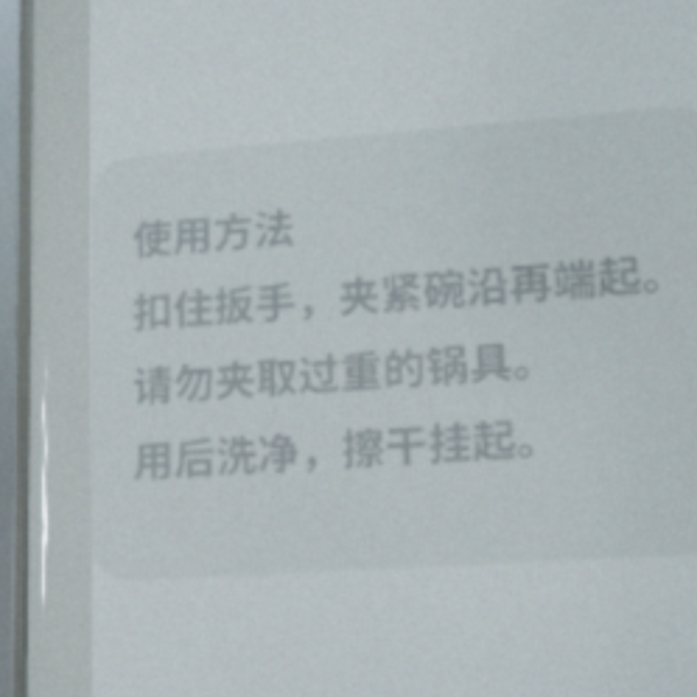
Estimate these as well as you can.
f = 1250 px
> From the viewpoint of this shot, is pixel x=606, y=401 under 0.05 meters away? Write 1 for yes and 0 for no.
0
> need distance pixel x=152, y=583 to pixel x=362, y=54
Tell me briefly.
I get 0.053 meters.
> How far into the scene is pixel x=152, y=583, counting from the camera? Tell me briefly.
Its depth is about 0.113 meters.
> Quick check: how far is pixel x=454, y=300 from pixel x=494, y=34? Tell me briefly.
Somewhere around 0.025 meters.
